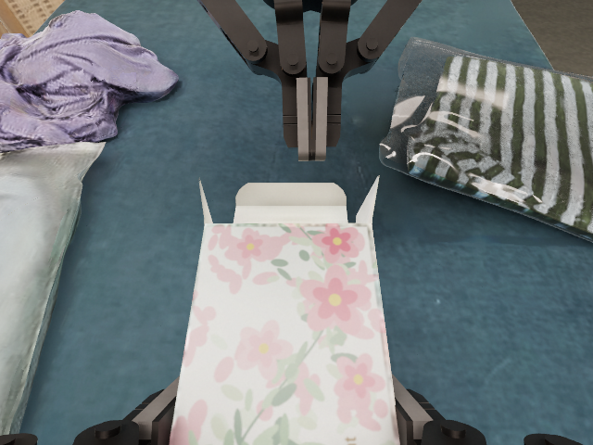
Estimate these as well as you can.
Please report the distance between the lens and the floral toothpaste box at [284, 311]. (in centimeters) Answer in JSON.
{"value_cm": 10}
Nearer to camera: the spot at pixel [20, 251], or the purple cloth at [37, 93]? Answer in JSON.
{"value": "spot at pixel [20, 251]"}
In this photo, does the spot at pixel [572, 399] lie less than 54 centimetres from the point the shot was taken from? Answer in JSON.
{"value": true}
